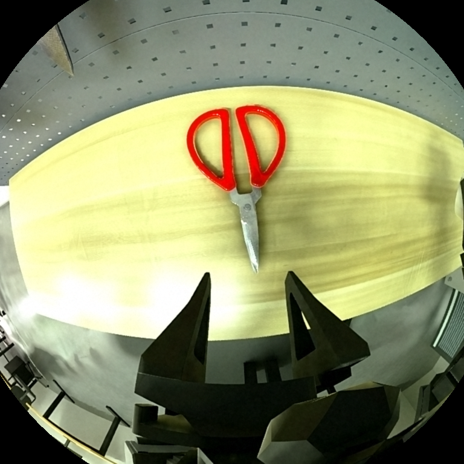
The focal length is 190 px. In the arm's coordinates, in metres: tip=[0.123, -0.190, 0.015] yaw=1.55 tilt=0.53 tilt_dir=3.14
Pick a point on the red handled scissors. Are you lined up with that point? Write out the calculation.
Red handled scissors: at (259, 176)
Spot straight below the gripper: (245, 255)
Gap right in the image: about 0.011 m
Gap up in the image: about 0.075 m
Image right, in the arm's axes = (cos(yaw), sin(yaw)) = (cos(1.55), sin(1.55)) = (0.021, 1.000)
Image up, in the arm's axes = (-sin(yaw), cos(yaw)) = (-1.000, 0.021)
Move = gap right * image right + gap up * image up = 0.011 * (0.021, 1.000) + 0.075 * (-1.000, 0.021) = (-0.075, 0.013) m
Goal = tip + move = (0.123, -0.190) + (-0.075, 0.013) = (0.048, -0.177) m
Length of the move = sqrt((-0.075)^2 + 0.013^2) = 0.076 m
Lined up (within 0.02 m)? 0.076 >= 0.02, so no
